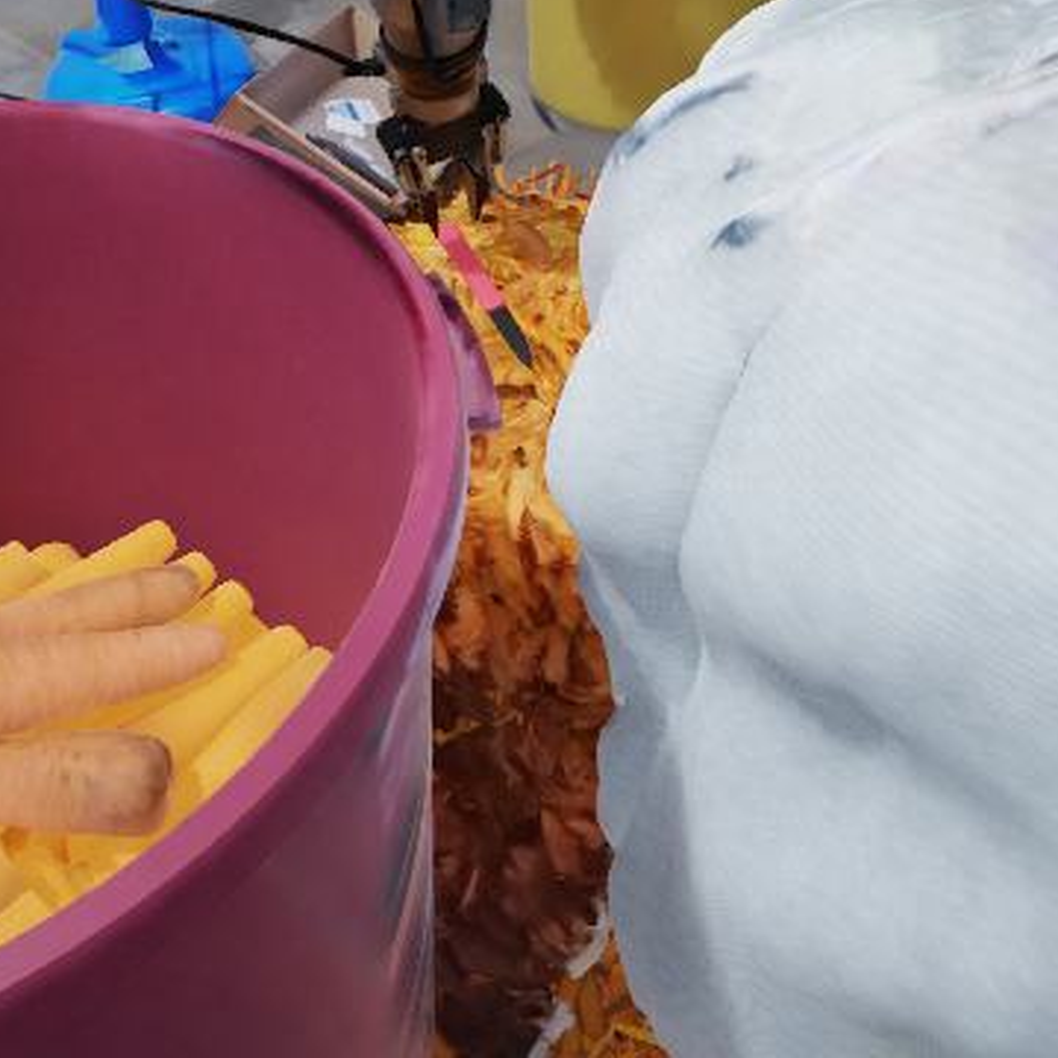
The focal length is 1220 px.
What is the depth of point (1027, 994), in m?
0.36
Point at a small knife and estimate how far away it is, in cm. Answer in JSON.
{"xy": [504, 318], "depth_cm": 91.2}
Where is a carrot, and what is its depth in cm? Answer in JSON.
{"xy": [48, 768], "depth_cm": 53.1}
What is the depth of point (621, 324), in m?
0.40
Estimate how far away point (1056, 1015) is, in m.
0.36
